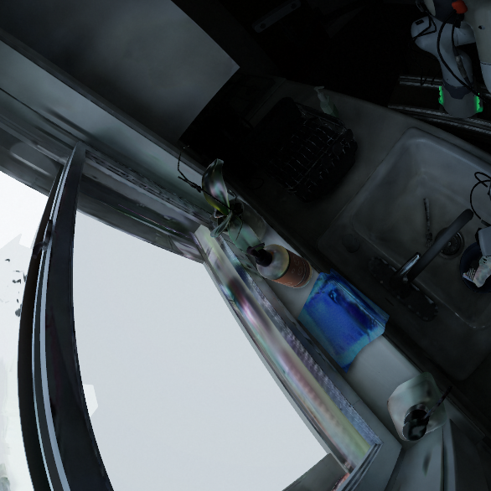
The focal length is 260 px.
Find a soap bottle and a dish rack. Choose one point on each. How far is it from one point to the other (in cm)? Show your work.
Soap bottle: pixel (282, 259), depth ≈ 46.0 cm
Dish rack: pixel (304, 144), depth ≈ 104.4 cm
Offset in the image plane ≈ 40.5 cm
Depth offset = 104.4 - 46.0 = 58.4 cm
Total distance = sqrt(offset in the image plane^2 + depth offset^2) = sqrt(40.5^2 + 58.4^2) = 71.1 cm
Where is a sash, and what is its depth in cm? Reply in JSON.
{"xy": [63, 357], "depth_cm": 12.7}
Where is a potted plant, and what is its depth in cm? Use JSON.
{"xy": [248, 229], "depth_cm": 55.8}
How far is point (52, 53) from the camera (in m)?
0.395
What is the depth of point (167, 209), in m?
0.665
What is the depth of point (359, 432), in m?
0.311
